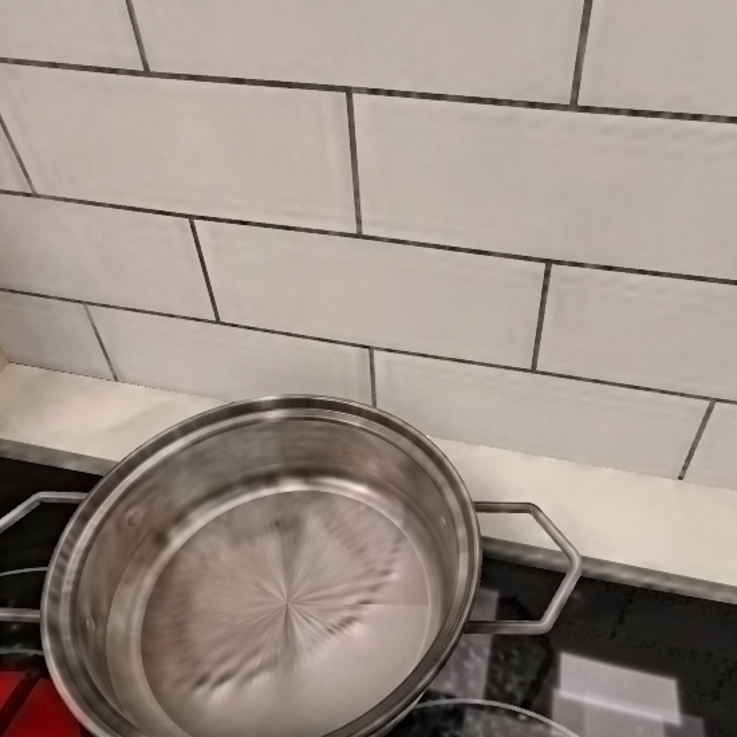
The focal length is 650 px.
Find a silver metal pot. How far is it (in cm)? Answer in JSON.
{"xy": [260, 574], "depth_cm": 17.8}
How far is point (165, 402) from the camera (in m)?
0.233
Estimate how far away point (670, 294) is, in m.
0.161
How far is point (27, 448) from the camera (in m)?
0.213
